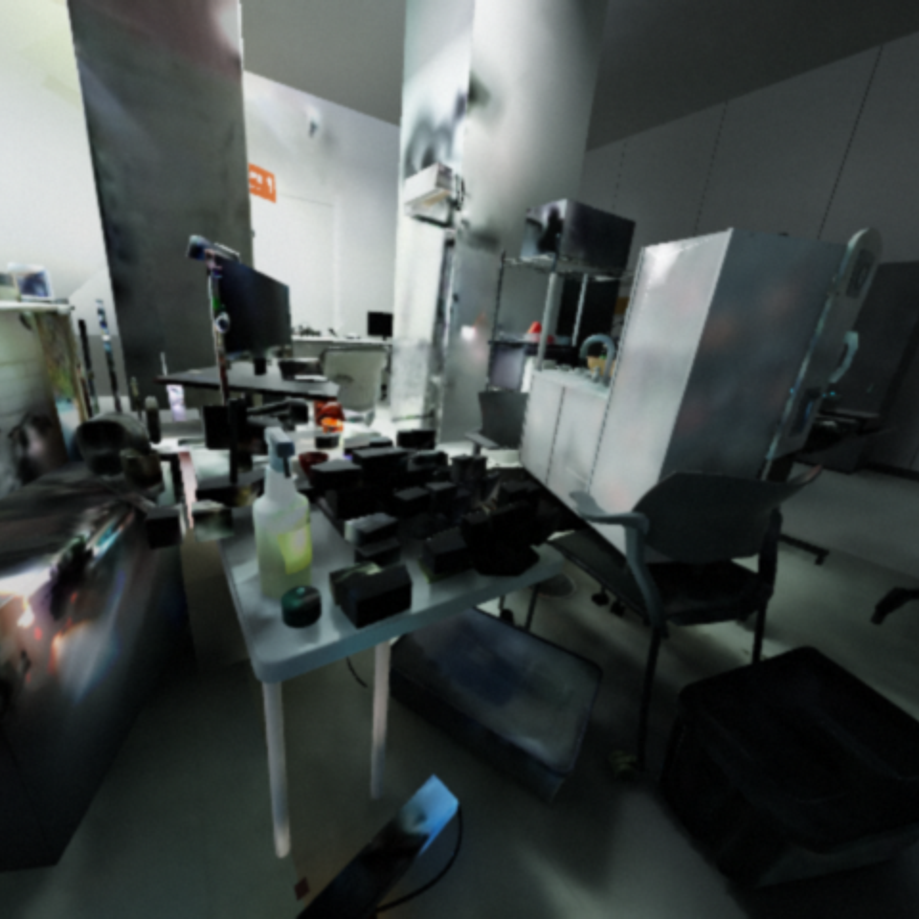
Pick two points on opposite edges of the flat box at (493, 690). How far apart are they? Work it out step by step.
Real size ~ 37.9 cm
Opposite edges: (459, 742), (532, 634)
Apparent size = sqrt((532 - 459)**2 + (742 - 634)**2) = 130 px
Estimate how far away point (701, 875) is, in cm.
83.1
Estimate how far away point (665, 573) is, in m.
1.139
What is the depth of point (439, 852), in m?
0.839
